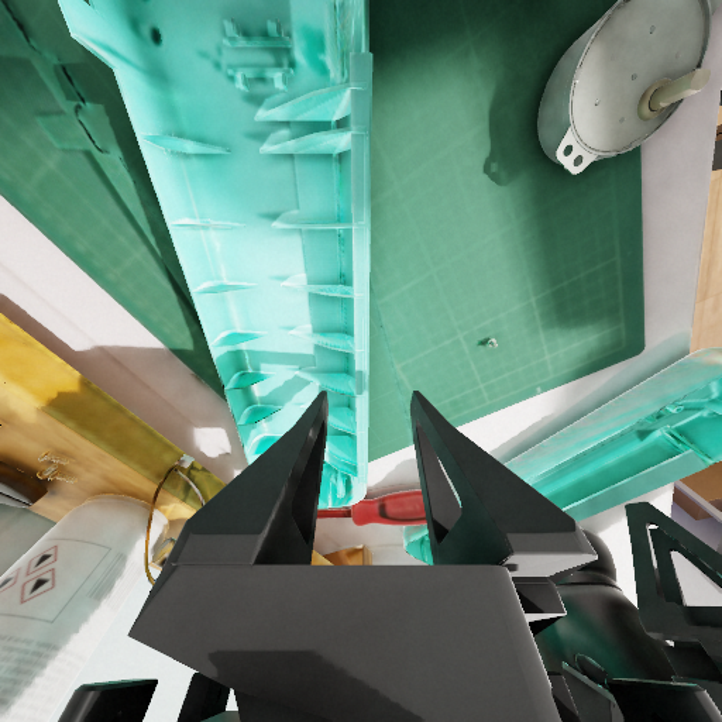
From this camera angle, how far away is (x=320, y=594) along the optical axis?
0.143 feet

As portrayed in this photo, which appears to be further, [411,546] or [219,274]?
[411,546]

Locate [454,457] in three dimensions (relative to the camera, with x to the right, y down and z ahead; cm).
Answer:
(2.9, 3.0, 7.2)

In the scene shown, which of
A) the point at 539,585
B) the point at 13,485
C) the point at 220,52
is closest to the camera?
the point at 539,585

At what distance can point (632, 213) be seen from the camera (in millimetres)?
133

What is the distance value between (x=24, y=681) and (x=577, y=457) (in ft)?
1.222

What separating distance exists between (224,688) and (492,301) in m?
0.208

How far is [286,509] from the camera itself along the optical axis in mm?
65

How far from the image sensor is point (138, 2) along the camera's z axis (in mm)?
94

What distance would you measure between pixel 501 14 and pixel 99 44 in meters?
0.157

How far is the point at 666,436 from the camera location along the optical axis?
21.1cm

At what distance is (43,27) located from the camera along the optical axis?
101mm

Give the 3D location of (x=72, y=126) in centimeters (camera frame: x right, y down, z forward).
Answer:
(-14.2, -11.6, 11.6)

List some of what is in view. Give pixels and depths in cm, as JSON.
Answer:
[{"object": "grey motor", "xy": [650, 65], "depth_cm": 9.2}]

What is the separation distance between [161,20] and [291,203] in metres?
0.078

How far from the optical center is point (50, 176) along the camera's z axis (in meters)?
0.125

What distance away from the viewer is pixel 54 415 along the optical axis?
0.120 metres

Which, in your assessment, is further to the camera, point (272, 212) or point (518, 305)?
point (518, 305)
